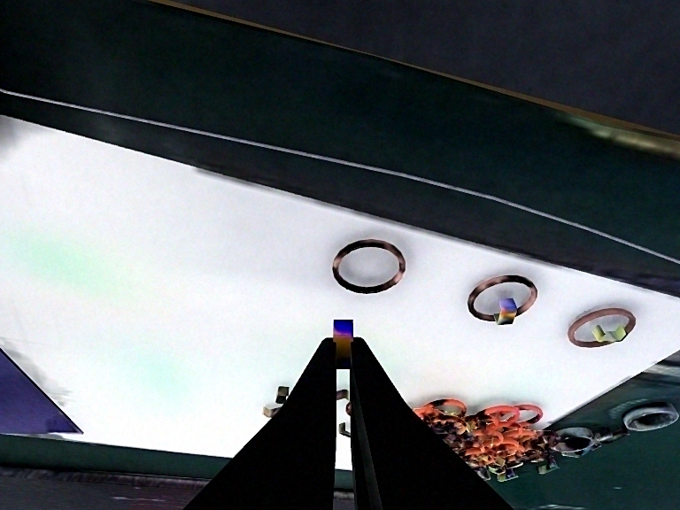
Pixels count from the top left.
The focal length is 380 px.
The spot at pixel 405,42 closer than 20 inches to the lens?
No
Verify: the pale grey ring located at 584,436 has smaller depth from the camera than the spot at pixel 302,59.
No
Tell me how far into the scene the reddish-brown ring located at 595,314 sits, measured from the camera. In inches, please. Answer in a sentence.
The reddish-brown ring located at 595,314 has a depth from the camera of 5.6 inches.
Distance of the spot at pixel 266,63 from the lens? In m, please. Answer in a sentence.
From the lens, the spot at pixel 266,63 is about 0.085 metres away.
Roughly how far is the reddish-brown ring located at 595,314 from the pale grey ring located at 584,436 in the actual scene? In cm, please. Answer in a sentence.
Measured point to point, the reddish-brown ring located at 595,314 and the pale grey ring located at 584,436 are 11.7 centimetres apart.
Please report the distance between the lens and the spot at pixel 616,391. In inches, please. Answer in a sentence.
The spot at pixel 616,391 lies at roughly 7.6 inches from the camera.
